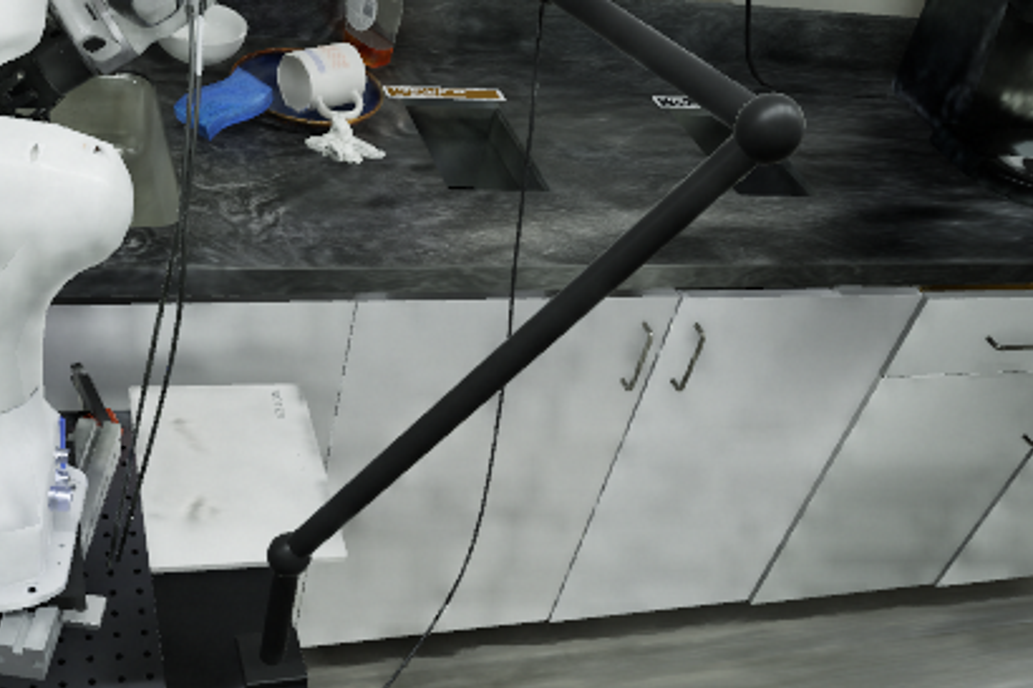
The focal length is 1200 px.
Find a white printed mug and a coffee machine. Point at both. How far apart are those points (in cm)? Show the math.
White printed mug: at (321, 71), depth ~ 162.4 cm
Coffee machine: at (988, 61), depth ~ 193.5 cm
Gap across the image ~ 106.1 cm
Depth gap = 193.5 - 162.4 = 31.1 cm
Distance = sqrt(gap across the image**2 + depth gap**2) = sqrt(106.1**2 + 31.1**2) = 110.6 cm
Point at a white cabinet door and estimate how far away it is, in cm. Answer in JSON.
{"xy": [862, 540], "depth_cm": 216.9}
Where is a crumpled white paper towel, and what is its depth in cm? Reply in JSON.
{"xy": [331, 144], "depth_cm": 159.6}
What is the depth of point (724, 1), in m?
2.039
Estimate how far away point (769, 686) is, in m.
2.221
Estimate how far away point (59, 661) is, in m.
1.085
